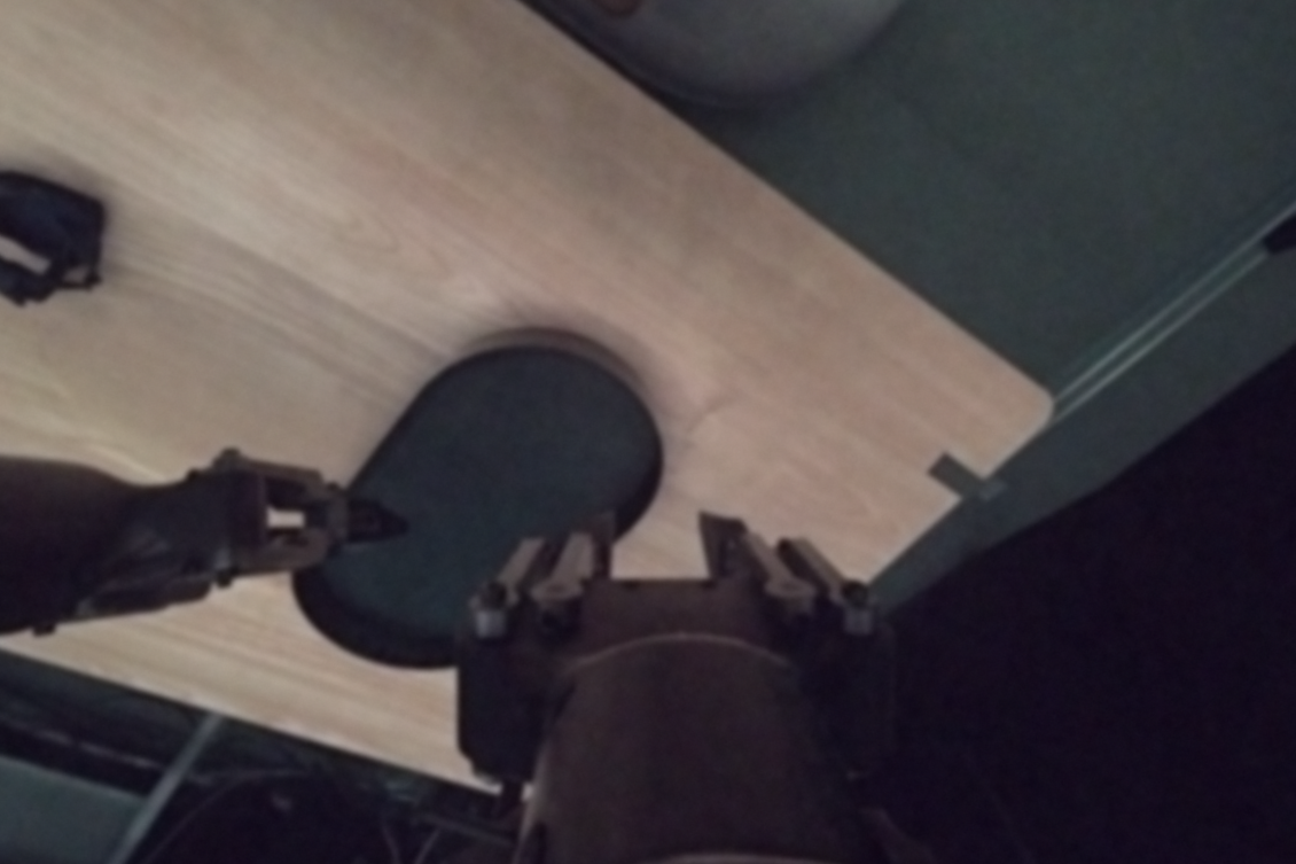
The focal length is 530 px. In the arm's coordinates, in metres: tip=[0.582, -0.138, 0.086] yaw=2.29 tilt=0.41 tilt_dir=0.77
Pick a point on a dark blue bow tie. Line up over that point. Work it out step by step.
Dark blue bow tie: pixel (64, 215)
Where the gripper would land: (648, 395)
Error right in the image ≈ -0.288 m
Error up in the image ≈ 0.107 m
Image right, in the arm's axes = (cos(yaw), sin(yaw)) = (cos(2.29), sin(2.29)) = (-0.659, 0.752)
Image up, in the arm's axes = (-sin(yaw), cos(yaw)) = (-0.752, -0.659)
Move = error right × image right + error up × image up = -0.288 × (-0.659, 0.752) + 0.107 × (-0.752, -0.659) = (0.109, -0.287) m
Target = tip + move = (0.582, -0.138) + (0.109, -0.287) = (0.691, -0.425) m
Distance to move = √(0.109² + (-0.287)²) = 0.307 m
Lined up already (within 0.02 m)? 0.307 ≥ 0.02, so no
